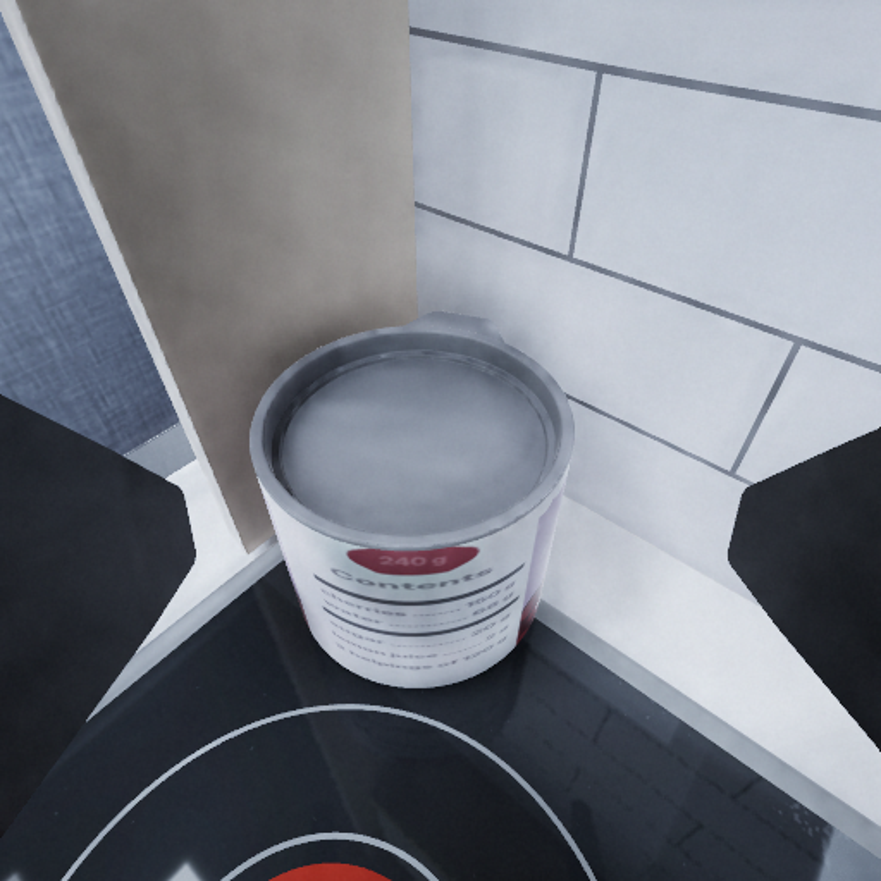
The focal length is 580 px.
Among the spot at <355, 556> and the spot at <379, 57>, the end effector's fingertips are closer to the spot at <355, 556>.
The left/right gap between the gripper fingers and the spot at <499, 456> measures 1 centimeter right.
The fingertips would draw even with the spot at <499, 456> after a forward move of 4 centimeters.
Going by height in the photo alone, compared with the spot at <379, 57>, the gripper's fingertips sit lower.
